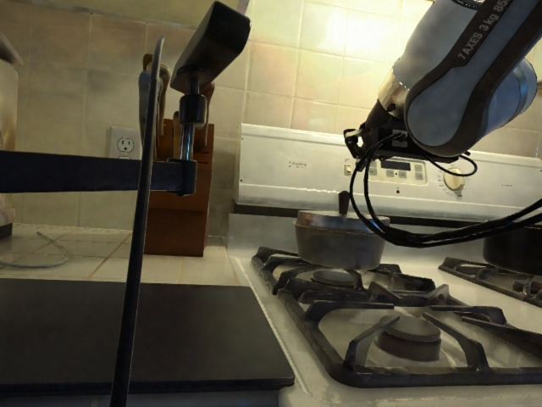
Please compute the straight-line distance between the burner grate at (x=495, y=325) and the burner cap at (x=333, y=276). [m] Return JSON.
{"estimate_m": 0.283}

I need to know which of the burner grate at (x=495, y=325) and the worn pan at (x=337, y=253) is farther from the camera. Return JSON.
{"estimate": "worn pan"}

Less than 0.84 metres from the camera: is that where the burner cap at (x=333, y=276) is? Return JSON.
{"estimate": true}

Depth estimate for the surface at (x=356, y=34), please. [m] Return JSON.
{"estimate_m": 0.890}

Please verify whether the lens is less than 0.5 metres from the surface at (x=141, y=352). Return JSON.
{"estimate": true}

